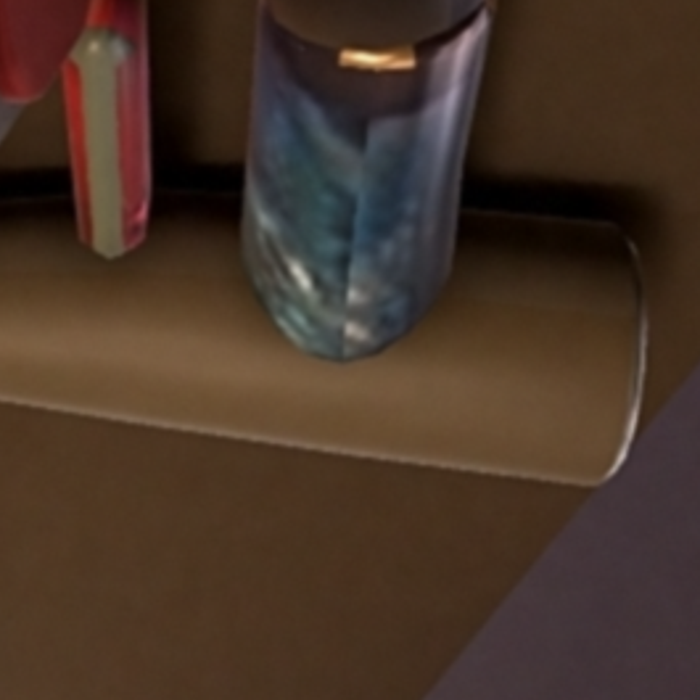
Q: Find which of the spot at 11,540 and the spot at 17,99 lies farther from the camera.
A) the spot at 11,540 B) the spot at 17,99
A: A) the spot at 11,540
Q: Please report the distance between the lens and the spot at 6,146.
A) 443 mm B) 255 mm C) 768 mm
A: B) 255 mm
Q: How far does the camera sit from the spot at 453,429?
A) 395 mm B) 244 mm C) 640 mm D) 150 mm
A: B) 244 mm
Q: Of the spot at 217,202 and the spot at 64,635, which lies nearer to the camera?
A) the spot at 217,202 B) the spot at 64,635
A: A) the spot at 217,202
